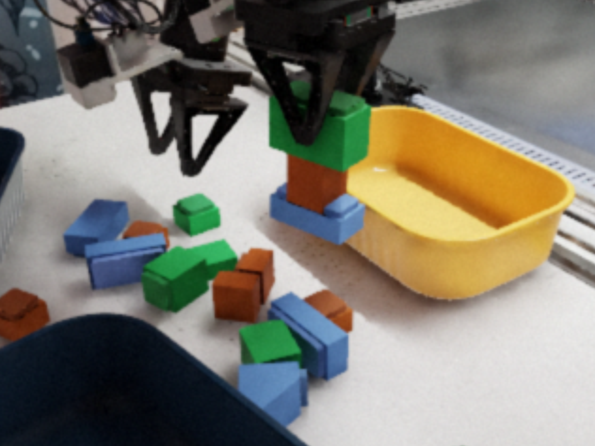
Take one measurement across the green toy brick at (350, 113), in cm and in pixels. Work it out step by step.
True span ≈ 3.6 cm
Endpoints: (338, 144), (357, 96)
Apparent span = √((357 − 338)² + (144 − 96)²) = 52 px
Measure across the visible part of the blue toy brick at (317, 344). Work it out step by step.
True span ≈ 6.8 cm
Endpoints: (271, 308), (348, 368)
Apparent span = √((348 − 271)² + (368 − 308)²) = 98 px
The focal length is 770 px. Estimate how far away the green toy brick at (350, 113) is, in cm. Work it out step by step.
Distance = focal length × true span ÷ apparent span = 770 × 3.6 ÷ 52 = 53.3 cm
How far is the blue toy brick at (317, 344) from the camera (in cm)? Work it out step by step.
Distance = focal length × true span ÷ apparent span = 770 × 6.8 ÷ 98 = 53.4 cm
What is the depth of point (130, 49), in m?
0.63
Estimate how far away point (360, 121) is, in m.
0.52
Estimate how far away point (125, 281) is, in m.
0.63
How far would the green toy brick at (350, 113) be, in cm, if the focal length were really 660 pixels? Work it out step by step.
Distance = focal length × true span ÷ apparent span = 660 × 3.6 ÷ 52 = 45.7 cm
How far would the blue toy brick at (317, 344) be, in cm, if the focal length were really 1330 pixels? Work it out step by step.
Distance = focal length × true span ÷ apparent span = 1330 × 6.8 ÷ 98 = 92.3 cm
